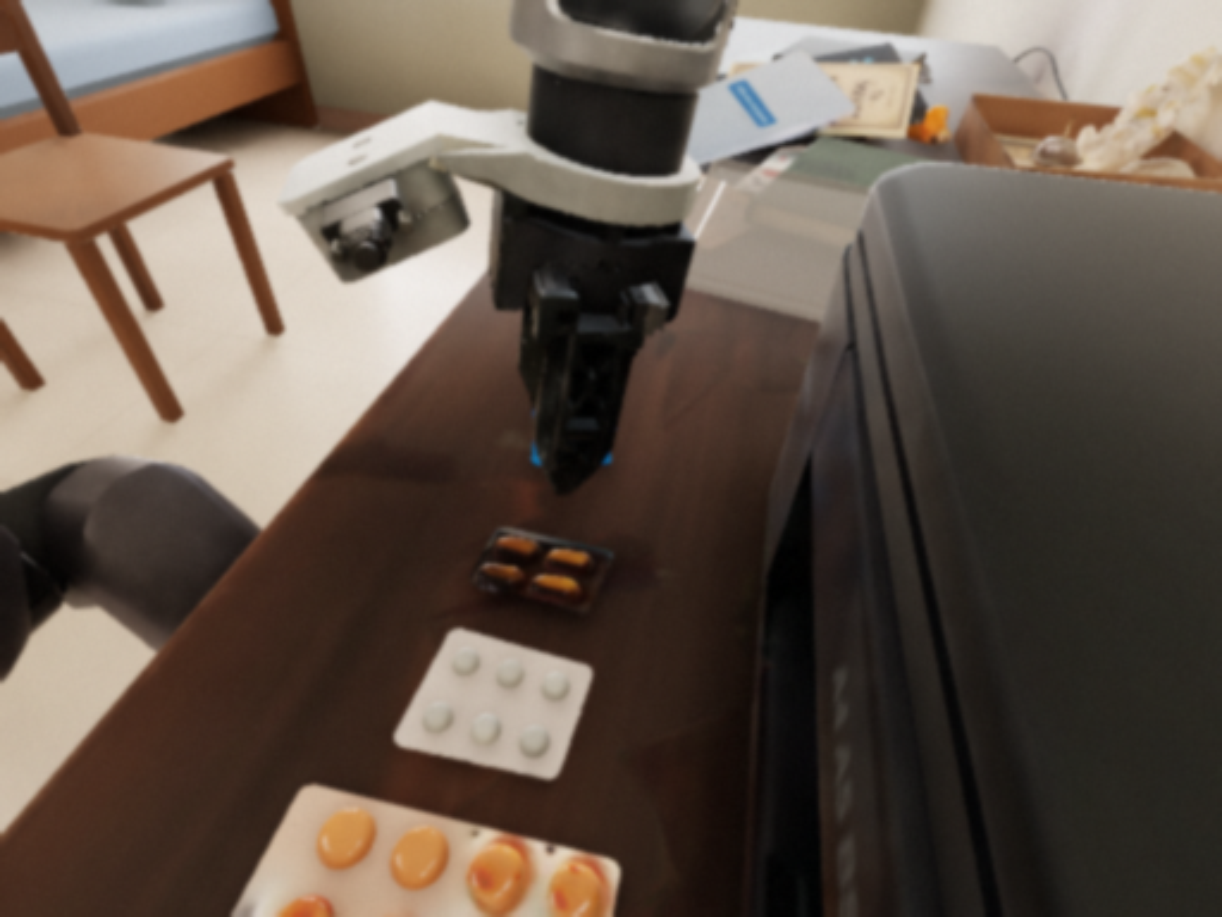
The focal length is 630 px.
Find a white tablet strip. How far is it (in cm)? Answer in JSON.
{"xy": [514, 696], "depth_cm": 23.8}
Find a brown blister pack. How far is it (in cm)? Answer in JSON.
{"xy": [547, 576], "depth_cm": 27.0}
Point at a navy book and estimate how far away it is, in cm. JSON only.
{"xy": [860, 58], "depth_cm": 72.7}
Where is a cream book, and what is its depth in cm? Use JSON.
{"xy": [874, 96], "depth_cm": 67.1}
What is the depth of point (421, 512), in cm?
30.3
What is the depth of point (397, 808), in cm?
20.7
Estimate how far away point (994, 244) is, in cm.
17.0
